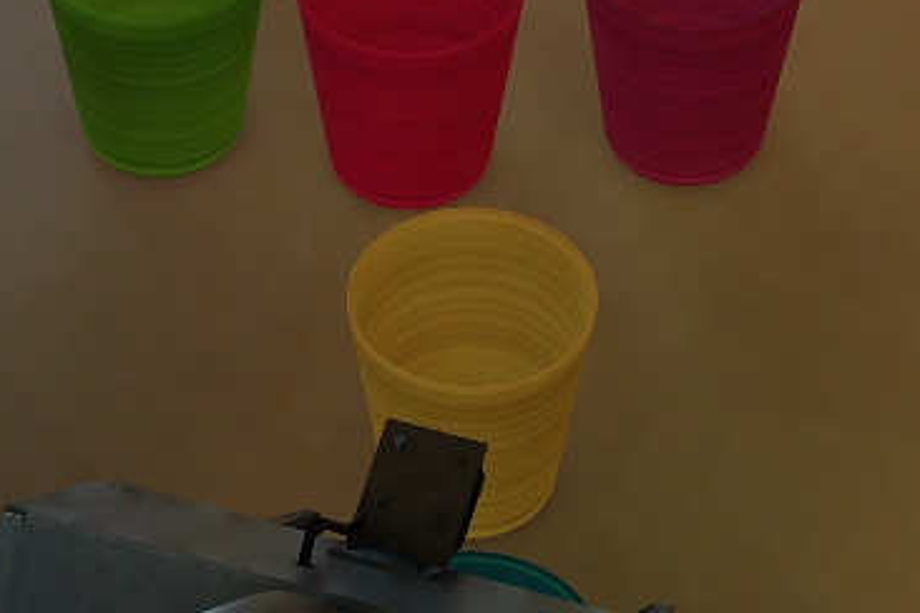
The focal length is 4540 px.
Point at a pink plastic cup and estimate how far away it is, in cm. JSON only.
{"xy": [403, 101], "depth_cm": 146.2}
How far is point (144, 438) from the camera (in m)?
1.430
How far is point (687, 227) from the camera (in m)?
1.509
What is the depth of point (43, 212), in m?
1.501
